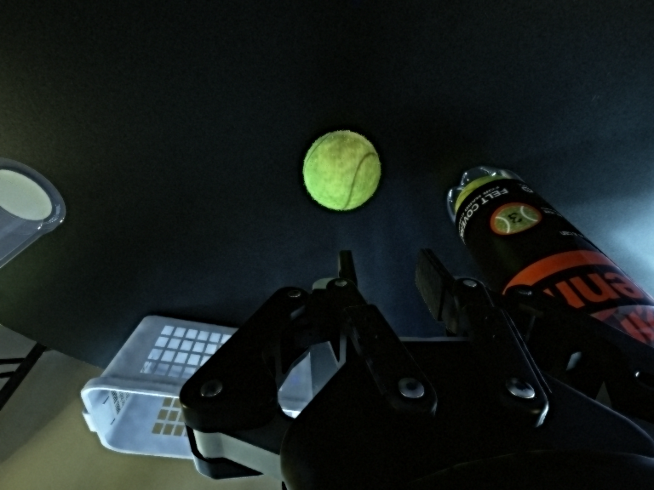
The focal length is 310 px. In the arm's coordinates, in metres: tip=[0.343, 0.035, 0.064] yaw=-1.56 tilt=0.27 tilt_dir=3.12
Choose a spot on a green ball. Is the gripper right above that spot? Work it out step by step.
Green ball: at (352, 169)
Going straight down, the gripper lands at: (365, 179)
Error right in the image: about -0.011 m
Error up in the image: about 0.009 m
Image right, in the arm's axes = (cos(yaw), sin(yaw)) = (cos(-1.56), sin(-1.56)) = (0.011, -1.000)
Image up, in the arm's axes = (-sin(yaw), cos(yaw)) = (1.000, 0.011)
Move = error right * image right + error up * image up = -0.011 * (0.011, -1.000) + 0.009 * (1.000, 0.011) = (0.009, 0.011) m
Goal = tip + move = (0.343, 0.035) + (0.009, 0.011) = (0.352, 0.046) m
Length of the move = sqrt(0.009^2 + 0.011^2) = 0.014 m
Lined up (within 0.02 m)? 0.014 < 0.02, so yes
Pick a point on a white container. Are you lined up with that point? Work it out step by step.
White container: at (173, 341)
Going straight down, the gripper lands at: (365, 179)
Error right in the image: about -0.268 m
Error up in the image: about -0.308 m
Image right, in the arm's axes = (cos(yaw), sin(yaw)) = (cos(-1.56), sin(-1.56)) = (0.011, -1.000)
Image up, in the arm's axes = (-sin(yaw), cos(yaw)) = (1.000, 0.011)
Move = error right * image right + error up * image up = -0.268 * (0.011, -1.000) + (-0.308) * (1.000, 0.011) = (-0.311, 0.265) m
Goal = tip + move = (0.343, 0.035) + (-0.311, 0.265) = (0.032, 0.300) m
Length of the move = sqrt((-0.311)^2 + 0.265^2) = 0.409 m
Lined up (within 0.02 m)? 0.409 >= 0.02, so no
